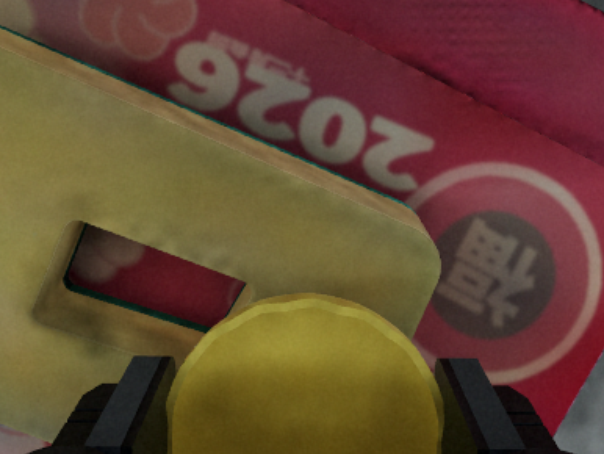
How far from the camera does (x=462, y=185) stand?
0.636ft

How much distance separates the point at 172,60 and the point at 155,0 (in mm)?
13

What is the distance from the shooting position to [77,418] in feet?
0.451

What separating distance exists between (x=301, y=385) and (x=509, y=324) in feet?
0.201

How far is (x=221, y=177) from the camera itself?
165 mm

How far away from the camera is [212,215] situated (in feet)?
0.546

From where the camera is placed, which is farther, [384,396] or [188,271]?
[188,271]

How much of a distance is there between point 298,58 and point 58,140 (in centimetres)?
5.5

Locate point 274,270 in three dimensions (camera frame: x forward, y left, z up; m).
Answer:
(0.169, 0.005, -0.008)

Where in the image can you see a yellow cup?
(340, 418)

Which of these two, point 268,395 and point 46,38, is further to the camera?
point 46,38

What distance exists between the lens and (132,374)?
0.473 feet

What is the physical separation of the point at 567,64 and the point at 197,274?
95 millimetres

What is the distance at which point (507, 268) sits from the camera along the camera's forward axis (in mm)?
198

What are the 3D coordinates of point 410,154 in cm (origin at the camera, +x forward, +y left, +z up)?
(19.2, -2.4, 1.6)

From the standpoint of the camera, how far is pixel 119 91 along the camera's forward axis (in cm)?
17.0

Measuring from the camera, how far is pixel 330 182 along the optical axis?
0.176m

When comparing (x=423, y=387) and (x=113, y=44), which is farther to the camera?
(x=113, y=44)
